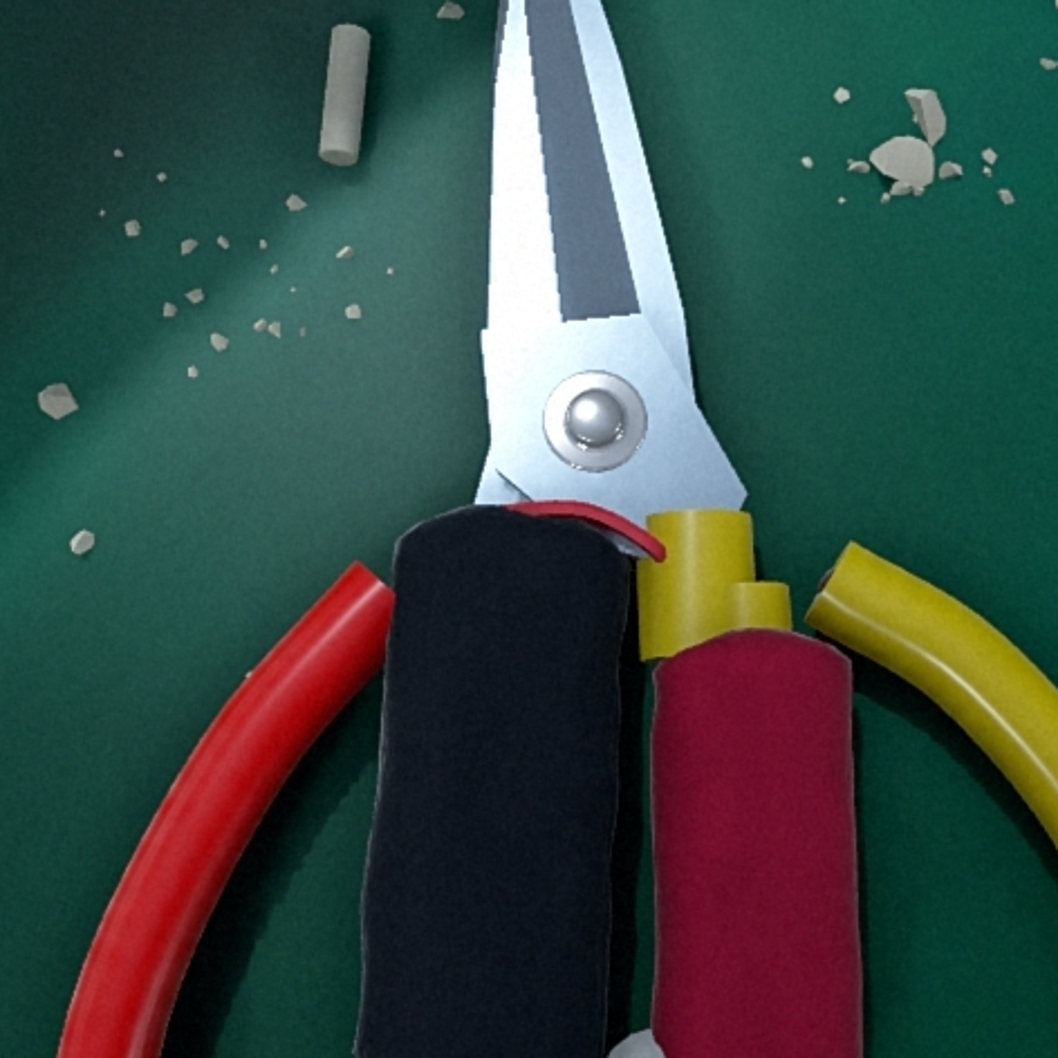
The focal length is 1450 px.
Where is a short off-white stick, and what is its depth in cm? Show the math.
Position in the image: (355, 61)
Edge pixels: (337, 165), (351, 24)
Size in pixels = sqrt((351 - 337)^2 + (165 - 24)^2) = 142 px
Real size ≈ 1.7 cm
Distance from the camera = focal length * real size / size in pixels = 1450 * 1.7 / 142 = 17.4 cm
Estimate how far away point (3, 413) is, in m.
0.166
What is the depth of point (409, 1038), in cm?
13.6
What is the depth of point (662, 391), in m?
0.154
